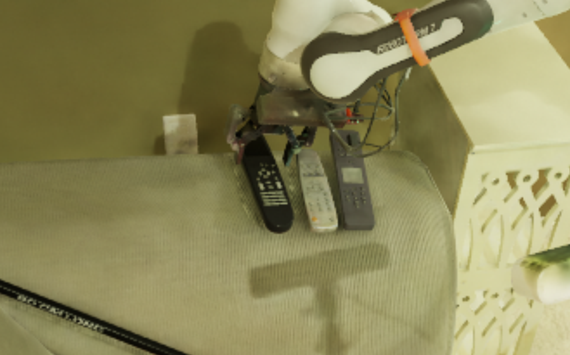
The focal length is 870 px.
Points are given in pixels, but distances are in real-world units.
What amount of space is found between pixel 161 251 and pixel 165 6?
25.22 inches

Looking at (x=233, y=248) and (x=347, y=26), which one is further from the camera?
(x=233, y=248)

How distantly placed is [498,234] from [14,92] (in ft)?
3.445

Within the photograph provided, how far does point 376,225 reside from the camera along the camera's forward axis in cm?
139.8

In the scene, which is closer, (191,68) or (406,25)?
(406,25)

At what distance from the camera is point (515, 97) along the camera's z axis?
1.538m

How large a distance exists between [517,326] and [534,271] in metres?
1.233

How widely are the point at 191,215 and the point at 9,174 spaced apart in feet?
1.010

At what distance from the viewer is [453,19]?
1.064 metres

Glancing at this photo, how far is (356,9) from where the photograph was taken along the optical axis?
119.3 centimetres

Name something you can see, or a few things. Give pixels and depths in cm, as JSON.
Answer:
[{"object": "dark grey remote control", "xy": [356, 206], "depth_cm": 138.4}, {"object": "light grey remote control", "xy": [324, 217], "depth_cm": 135.7}]

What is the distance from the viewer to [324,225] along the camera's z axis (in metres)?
1.348

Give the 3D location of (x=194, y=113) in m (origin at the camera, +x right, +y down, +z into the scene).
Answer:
(-0.201, -0.143, 1.943)

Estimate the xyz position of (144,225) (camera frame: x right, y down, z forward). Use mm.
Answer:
(-214, 74, 1329)

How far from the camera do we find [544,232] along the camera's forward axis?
1.621 meters

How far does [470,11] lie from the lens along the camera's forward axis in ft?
3.457

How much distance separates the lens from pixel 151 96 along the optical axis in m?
1.898

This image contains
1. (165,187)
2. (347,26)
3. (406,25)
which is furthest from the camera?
(165,187)
